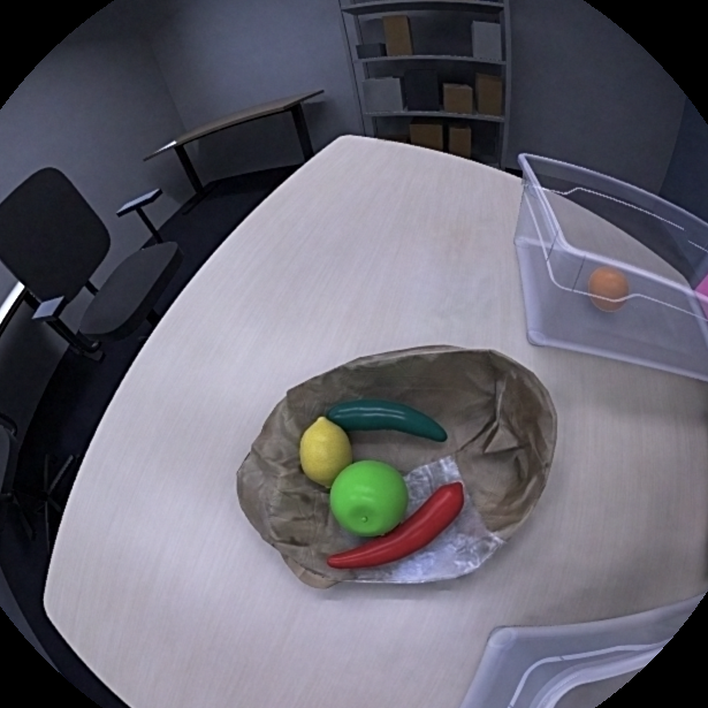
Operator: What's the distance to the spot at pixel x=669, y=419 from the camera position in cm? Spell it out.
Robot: Fifteen centimetres
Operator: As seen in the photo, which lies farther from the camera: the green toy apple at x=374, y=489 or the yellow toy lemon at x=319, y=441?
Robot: The yellow toy lemon
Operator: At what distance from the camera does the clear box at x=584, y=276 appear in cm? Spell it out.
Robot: Fourteen centimetres
